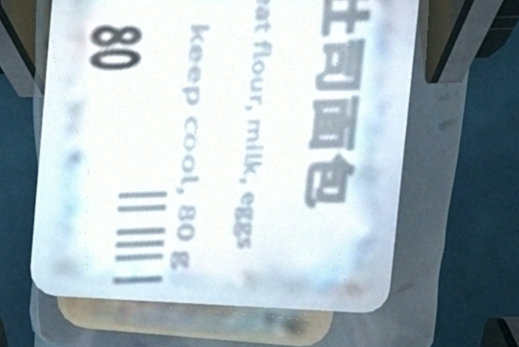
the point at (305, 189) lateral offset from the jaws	1.2cm to the right
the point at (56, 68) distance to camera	14.2cm
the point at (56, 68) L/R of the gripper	left
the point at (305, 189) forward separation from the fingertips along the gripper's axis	1.9cm
